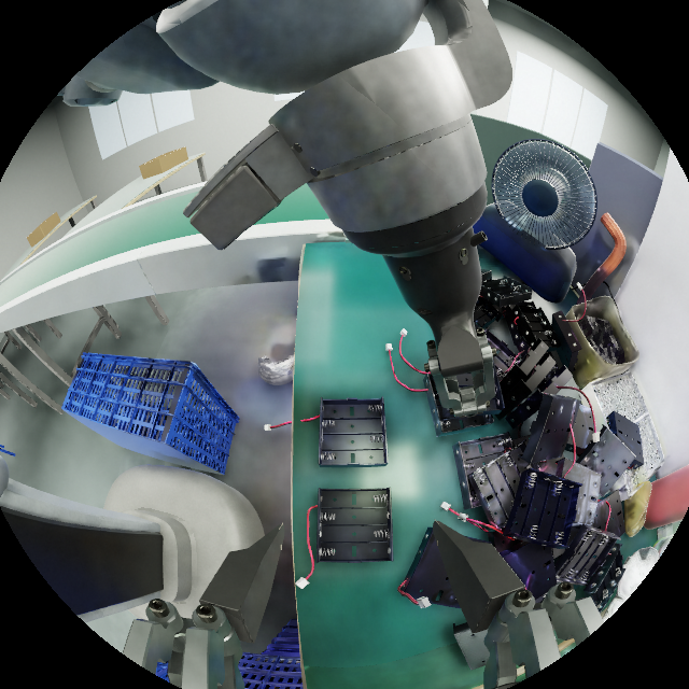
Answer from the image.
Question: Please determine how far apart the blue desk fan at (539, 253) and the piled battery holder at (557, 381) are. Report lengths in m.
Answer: Approx. 0.264m

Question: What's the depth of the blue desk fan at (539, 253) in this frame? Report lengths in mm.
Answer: Approx. 331mm

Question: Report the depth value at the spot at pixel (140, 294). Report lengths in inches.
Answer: Approx. 18.9in

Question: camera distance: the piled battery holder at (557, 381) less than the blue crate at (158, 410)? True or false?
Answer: True

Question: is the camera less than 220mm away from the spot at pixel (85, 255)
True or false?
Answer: False

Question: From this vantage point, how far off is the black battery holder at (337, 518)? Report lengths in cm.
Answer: Approx. 18.2cm

